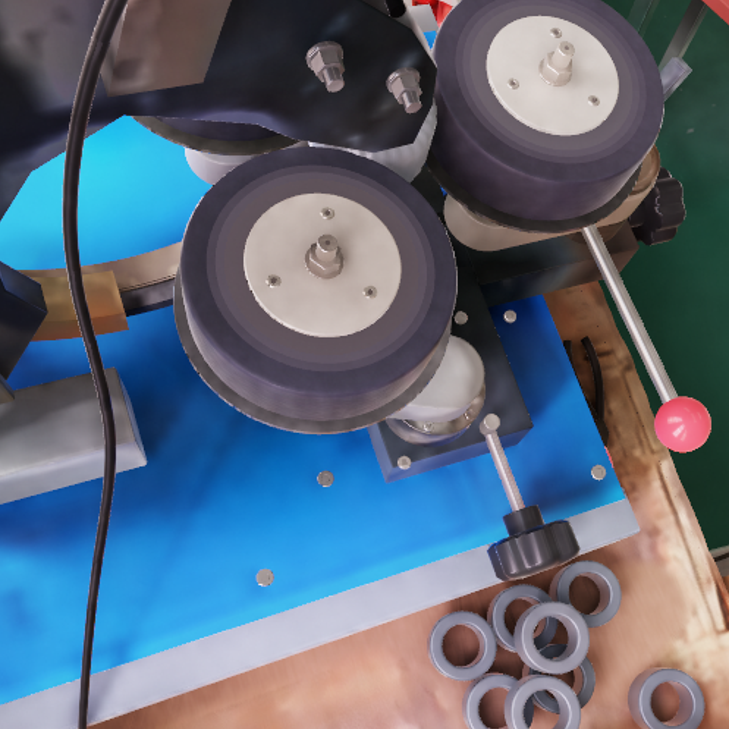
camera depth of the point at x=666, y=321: 165.3 cm
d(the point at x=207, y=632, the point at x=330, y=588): 8.5 cm
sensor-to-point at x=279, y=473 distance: 59.0 cm
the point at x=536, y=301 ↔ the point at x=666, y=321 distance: 109.1 cm
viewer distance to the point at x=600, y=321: 86.7 cm
